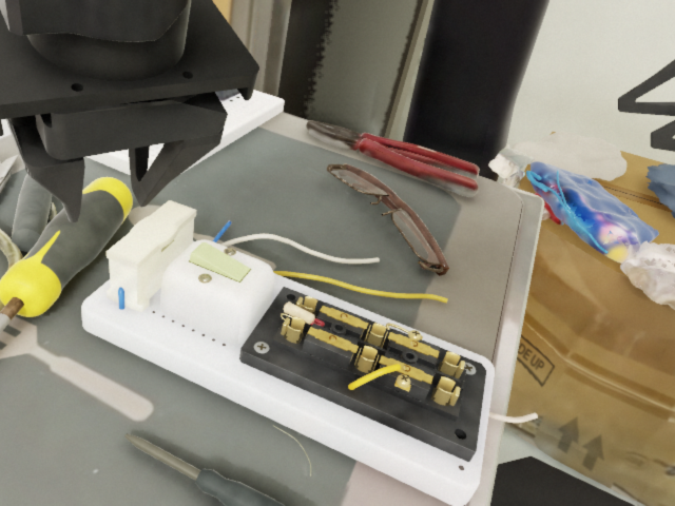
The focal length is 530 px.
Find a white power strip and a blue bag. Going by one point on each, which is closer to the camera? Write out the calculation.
White power strip: at (292, 338), depth ≈ 28.6 cm
Blue bag: at (591, 218), depth ≈ 82.0 cm
Depths: 28.6 < 82.0
Closer to the camera: white power strip
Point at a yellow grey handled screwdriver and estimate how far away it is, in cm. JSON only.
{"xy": [66, 242], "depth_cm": 32.7}
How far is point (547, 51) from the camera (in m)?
1.619
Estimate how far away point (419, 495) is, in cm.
25.7
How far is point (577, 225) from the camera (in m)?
0.827
